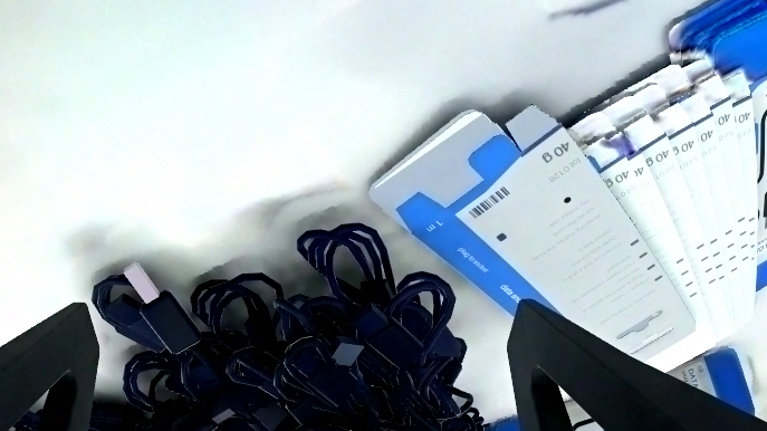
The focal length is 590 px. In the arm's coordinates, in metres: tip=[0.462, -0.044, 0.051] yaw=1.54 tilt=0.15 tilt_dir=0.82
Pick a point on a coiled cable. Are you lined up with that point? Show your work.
Coiled cable: pixel (318, 379)
Going straight down, the gripper lands at: (262, 84)
Error right in the picture ≈ 0.014 m
Error up in the picture ≈ -0.111 m
Picture right, in the arm's axes = (cos(yaw), sin(yaw)) = (cos(1.54), sin(1.54)) = (0.031, 1.000)
Picture up, in the arm's axes = (-sin(yaw), cos(yaw)) = (-1.000, 0.031)
Move = error right × picture right + error up × picture up = 0.014 × (0.031, 1.000) + (-0.111) × (-1.000, 0.031) = (0.111, 0.011) m
New position = tip + move = (0.462, -0.044) + (0.111, 0.011) = (0.573, -0.033) m
Length of the move = √(0.111² + 0.011²) = 0.112 m
Lined up (within 0.02 m)? 0.112 ≥ 0.02, so no
